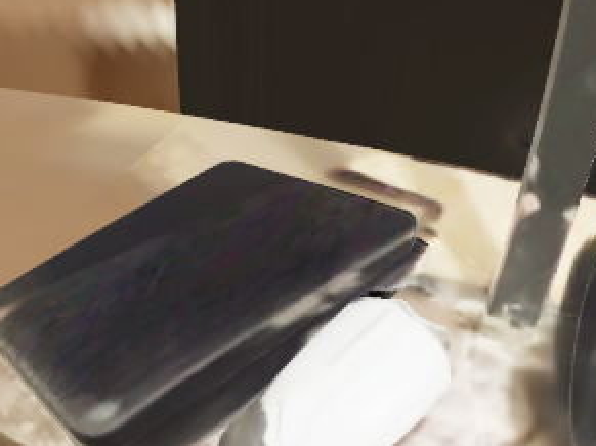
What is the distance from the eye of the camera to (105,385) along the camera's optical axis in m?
0.170

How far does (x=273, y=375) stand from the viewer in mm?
196

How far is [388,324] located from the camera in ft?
0.666

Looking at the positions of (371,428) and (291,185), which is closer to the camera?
(371,428)

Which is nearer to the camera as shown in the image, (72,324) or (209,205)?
(72,324)

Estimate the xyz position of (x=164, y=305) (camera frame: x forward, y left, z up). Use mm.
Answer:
(201, 47, -29)

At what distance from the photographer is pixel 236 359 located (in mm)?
190

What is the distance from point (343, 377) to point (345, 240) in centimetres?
7.7

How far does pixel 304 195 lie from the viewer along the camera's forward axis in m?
0.264

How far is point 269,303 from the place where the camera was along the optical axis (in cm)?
20.5

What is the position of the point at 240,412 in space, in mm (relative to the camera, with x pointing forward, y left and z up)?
(188, 19, -64)

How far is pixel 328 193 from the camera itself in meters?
0.266

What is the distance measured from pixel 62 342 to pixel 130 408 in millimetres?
38

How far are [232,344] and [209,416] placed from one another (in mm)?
25

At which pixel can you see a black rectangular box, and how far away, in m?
(140, 314), 0.197 m

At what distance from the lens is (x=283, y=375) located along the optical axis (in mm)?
187

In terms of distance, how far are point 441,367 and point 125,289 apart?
116 millimetres

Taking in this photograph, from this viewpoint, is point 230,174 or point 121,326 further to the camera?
point 230,174
